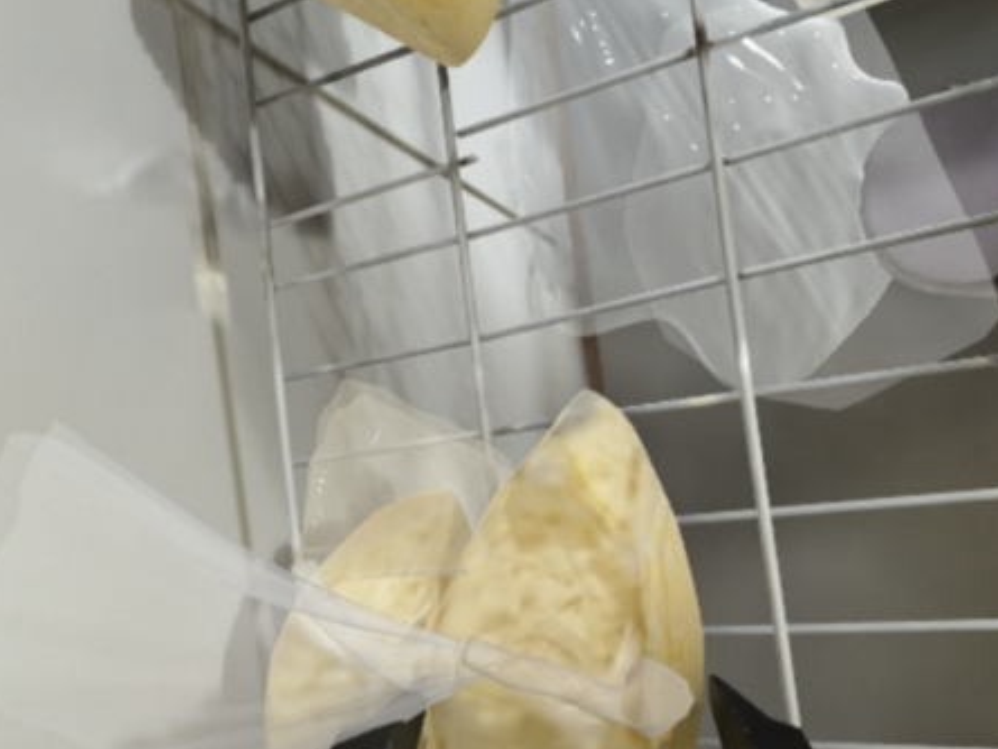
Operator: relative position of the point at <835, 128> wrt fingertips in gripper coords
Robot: Right 7.3 centimetres, up 14.9 centimetres, forward 3.2 centimetres
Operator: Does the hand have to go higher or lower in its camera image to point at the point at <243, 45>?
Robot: Up
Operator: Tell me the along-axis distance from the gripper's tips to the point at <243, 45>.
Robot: 11.6 centimetres
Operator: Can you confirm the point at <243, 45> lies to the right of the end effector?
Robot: No
